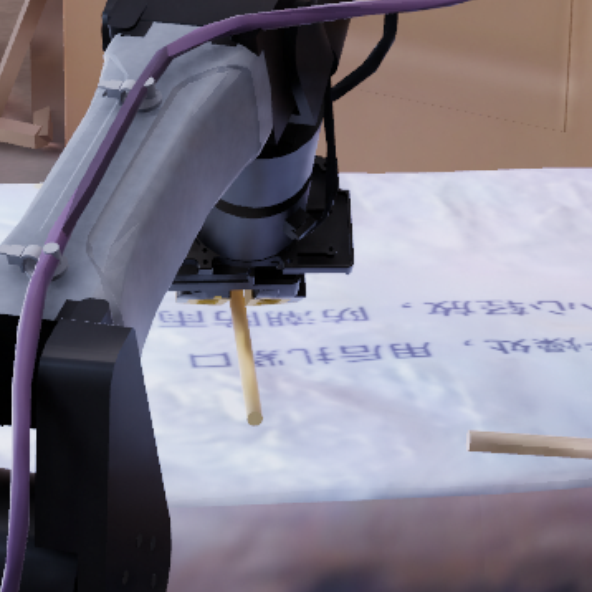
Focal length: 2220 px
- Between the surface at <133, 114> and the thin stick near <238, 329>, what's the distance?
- 0.270 m
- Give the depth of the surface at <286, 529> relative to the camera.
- 1.013 m
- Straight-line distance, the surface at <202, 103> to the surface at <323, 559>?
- 0.257 m
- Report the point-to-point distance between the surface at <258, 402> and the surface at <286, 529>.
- 0.060 m
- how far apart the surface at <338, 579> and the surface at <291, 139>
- 0.204 m
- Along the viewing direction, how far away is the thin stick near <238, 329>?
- 1.080 m
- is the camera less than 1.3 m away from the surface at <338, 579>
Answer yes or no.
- Yes
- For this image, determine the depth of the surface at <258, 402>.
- 1.006 m
